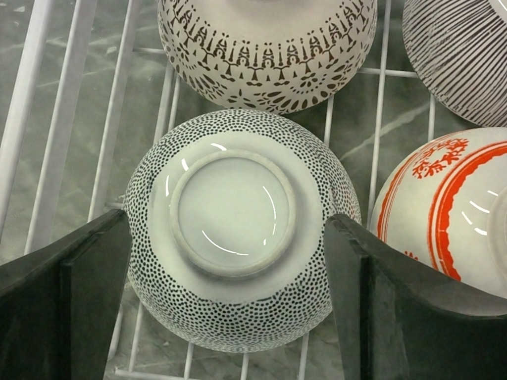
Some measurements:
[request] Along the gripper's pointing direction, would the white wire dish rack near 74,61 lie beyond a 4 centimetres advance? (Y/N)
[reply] Y.
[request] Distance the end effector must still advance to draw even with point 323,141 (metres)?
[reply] Approx. 0.12 metres.
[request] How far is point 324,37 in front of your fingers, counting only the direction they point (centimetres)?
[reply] Approx. 10 centimetres.
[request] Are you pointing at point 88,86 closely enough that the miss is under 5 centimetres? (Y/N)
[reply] N.
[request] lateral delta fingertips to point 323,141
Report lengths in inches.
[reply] Right 2 inches.
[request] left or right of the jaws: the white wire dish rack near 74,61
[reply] Left.
